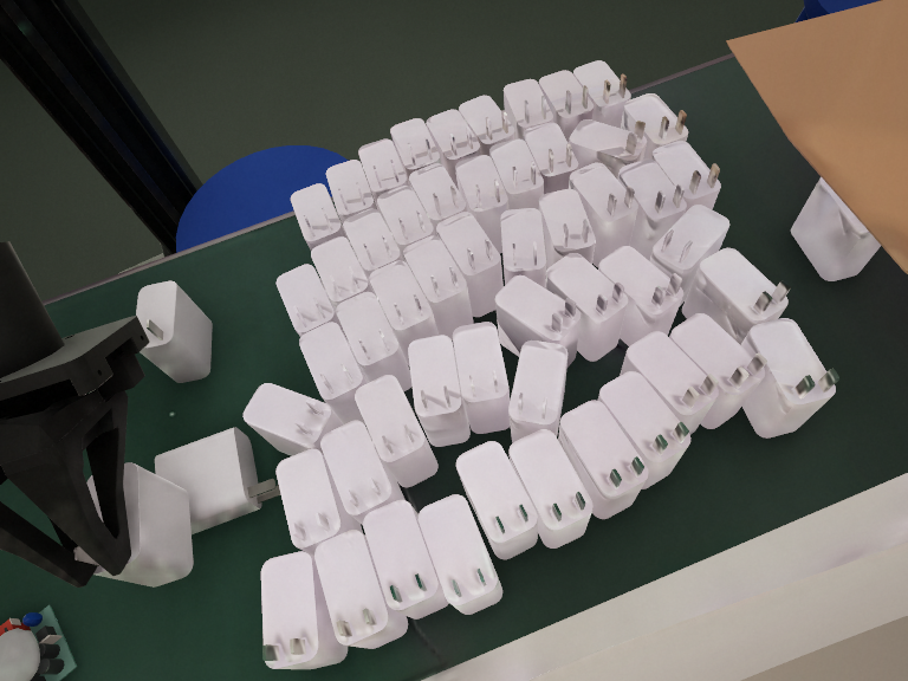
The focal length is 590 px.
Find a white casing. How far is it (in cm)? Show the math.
Pixel: (446, 427)
Edge pixels: (426, 338), (447, 445)
Size in pixels = sqrt((447 - 426)^2 + (445 - 338)^2) = 109 px
Physical size ≈ 7.0 cm
Depth = focal length * physical size / size in pixels = 590 * 7.0 / 109 = 37.9 cm
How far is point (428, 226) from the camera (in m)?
0.398
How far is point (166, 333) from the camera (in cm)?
38.0
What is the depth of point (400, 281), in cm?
37.8
